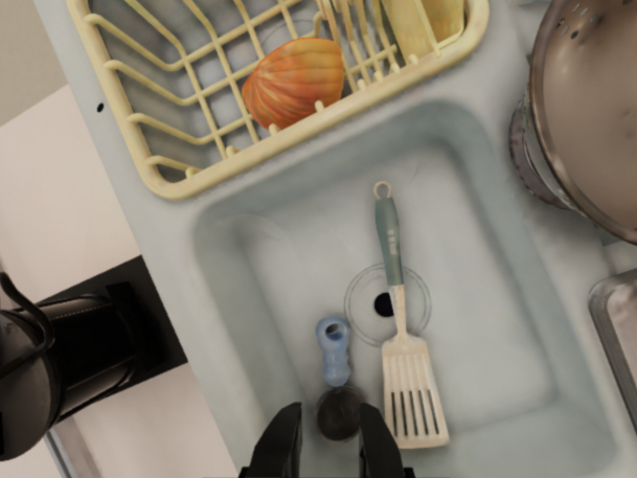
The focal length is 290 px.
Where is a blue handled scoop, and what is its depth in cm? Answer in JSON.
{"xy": [340, 427], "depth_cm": 21.4}
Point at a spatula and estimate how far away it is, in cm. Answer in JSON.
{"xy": [401, 353], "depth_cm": 21.1}
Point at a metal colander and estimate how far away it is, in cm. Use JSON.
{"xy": [599, 96], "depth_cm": 12.7}
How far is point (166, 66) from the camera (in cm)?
19.9
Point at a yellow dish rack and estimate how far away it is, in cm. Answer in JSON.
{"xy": [429, 50], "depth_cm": 13.4}
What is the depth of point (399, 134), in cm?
16.8
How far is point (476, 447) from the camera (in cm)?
18.9
